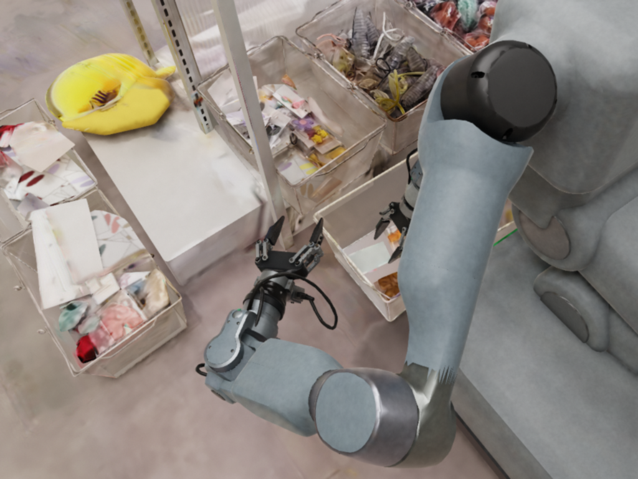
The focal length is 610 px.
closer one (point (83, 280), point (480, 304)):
Point (480, 304).
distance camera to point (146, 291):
1.20 metres.
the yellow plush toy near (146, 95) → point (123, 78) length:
0.09 metres.
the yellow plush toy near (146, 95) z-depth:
1.48 metres.
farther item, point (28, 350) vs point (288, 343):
Point (28, 350).
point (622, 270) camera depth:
0.82 metres.
